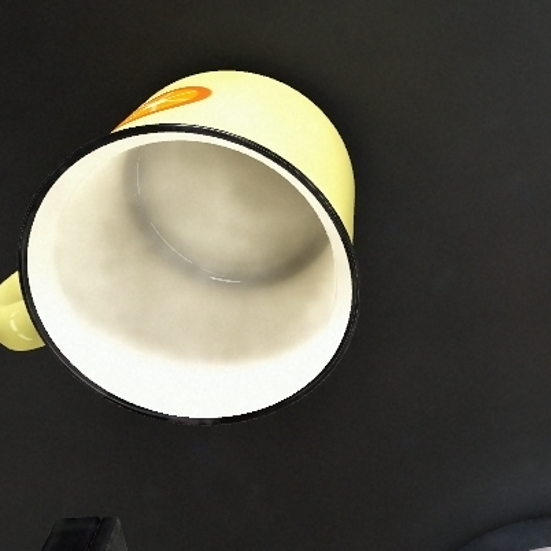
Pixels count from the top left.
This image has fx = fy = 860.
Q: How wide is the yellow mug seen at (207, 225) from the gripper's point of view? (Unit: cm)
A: Around 9.2 cm.
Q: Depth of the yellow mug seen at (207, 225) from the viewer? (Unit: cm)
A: Around 32.0 cm.
